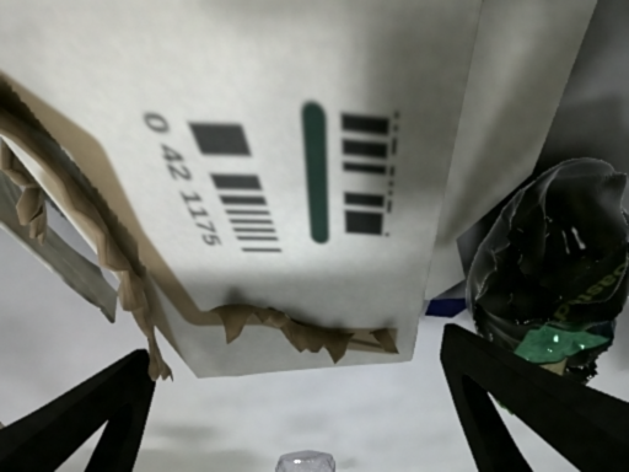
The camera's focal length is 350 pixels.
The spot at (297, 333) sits 8.3 cm from the camera.
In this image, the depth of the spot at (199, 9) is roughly 3.6 cm.
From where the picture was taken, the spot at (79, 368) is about 17.2 cm away.
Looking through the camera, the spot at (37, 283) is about 12.0 cm away.
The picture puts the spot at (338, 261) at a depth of 6.8 cm.
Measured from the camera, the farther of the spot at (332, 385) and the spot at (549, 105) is the spot at (332, 385).
